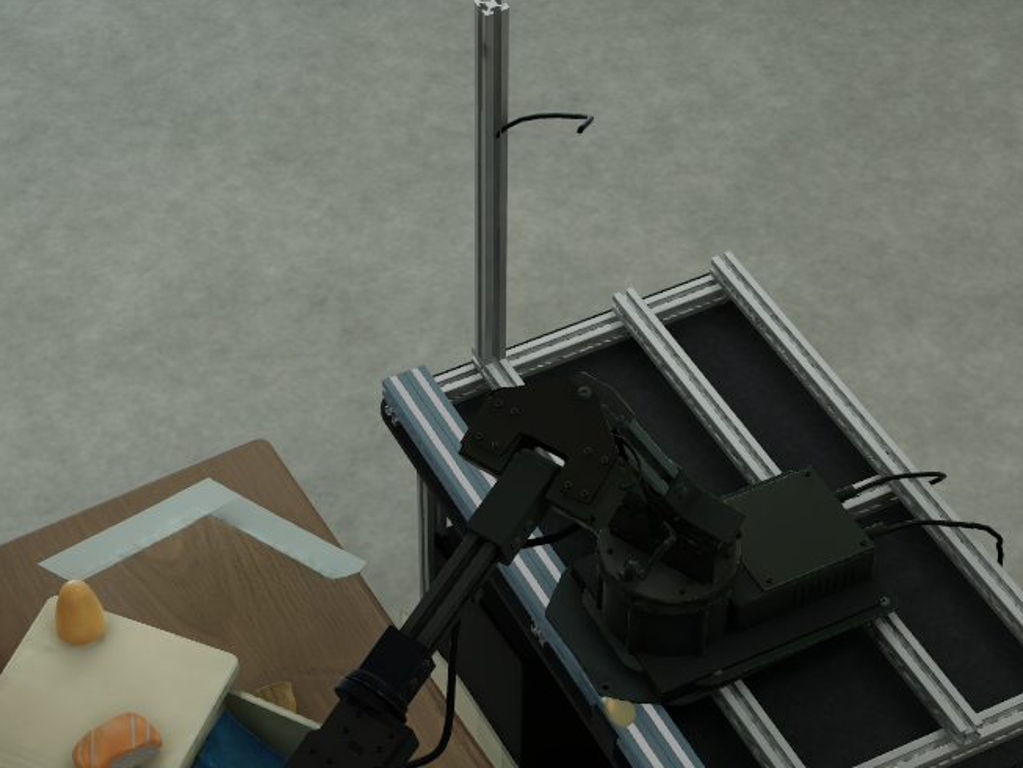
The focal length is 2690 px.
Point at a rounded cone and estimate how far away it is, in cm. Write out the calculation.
Location: (72, 615)
Endpoints: (80, 579), (80, 644)
Size in the image = 644 - 579 = 65 px
True size: about 4.7 cm
Distance from the camera = focal length * true size / size in the image = 2690 * 4.7 / 65 = 194.5 cm
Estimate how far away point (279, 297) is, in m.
3.201
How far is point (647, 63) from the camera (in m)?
3.478
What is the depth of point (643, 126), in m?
3.389
